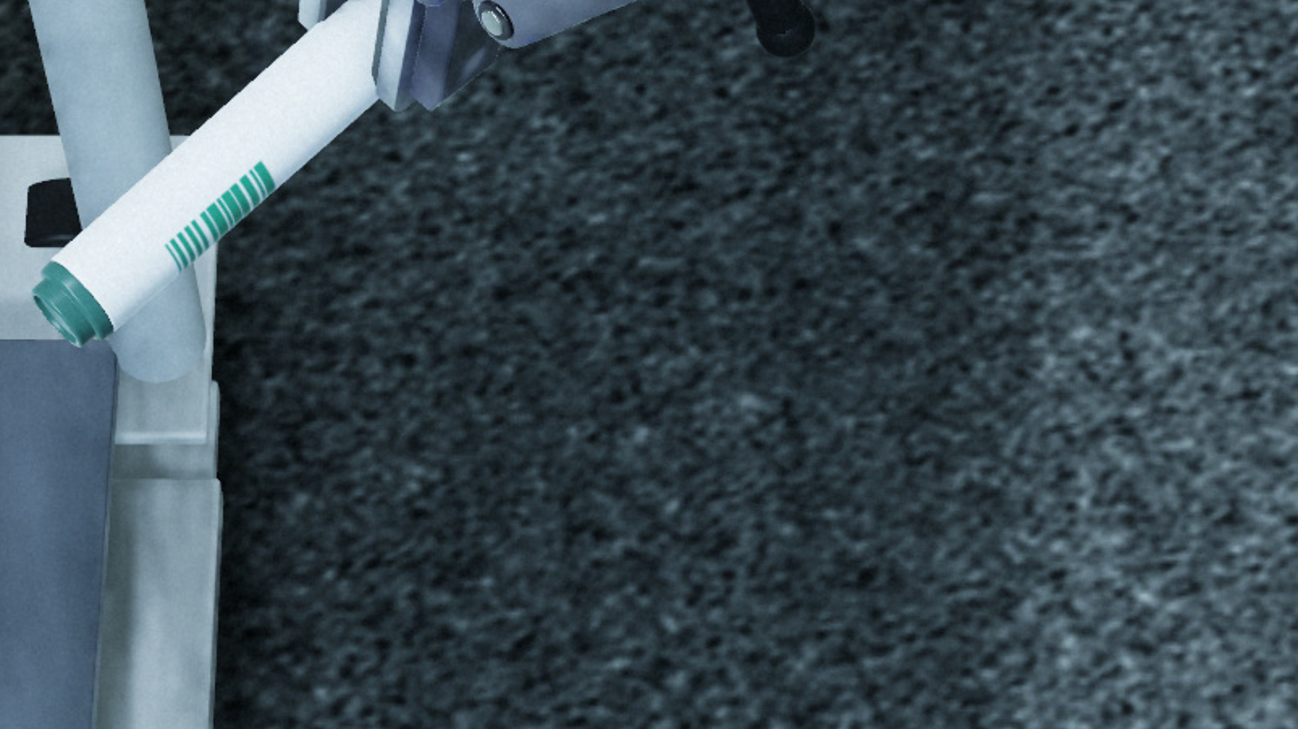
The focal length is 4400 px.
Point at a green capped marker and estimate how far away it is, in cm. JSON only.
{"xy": [154, 228], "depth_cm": 76.2}
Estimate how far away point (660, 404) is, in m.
1.674
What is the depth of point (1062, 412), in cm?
166.6
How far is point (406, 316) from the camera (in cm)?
169.4
